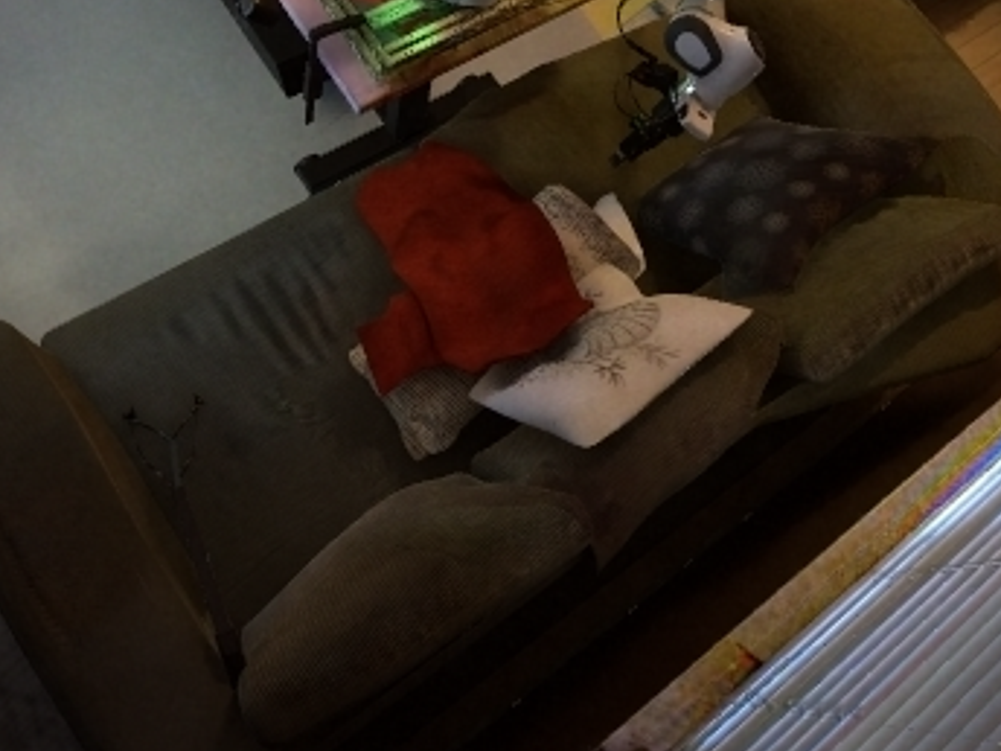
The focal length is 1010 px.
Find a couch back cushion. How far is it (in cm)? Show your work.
Location: (312, 662)
Edges: (239, 693), (537, 488)
Size in the image = √((537 − 239)² + (693 − 488)²) = 362 px
Real size ≈ 52.5 cm
Distance from the camera = focal length × real size / size in the image = 1010 × 52.5 / 362 = 146.5 cm
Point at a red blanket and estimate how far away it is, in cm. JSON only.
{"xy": [455, 231], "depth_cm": 201.9}
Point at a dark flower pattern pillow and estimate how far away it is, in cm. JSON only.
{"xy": [775, 181], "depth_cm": 203.7}
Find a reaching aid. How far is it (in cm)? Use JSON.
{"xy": [213, 604], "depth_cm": 150.1}
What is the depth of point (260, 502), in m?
1.86
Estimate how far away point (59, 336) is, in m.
1.84
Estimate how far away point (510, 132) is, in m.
2.18
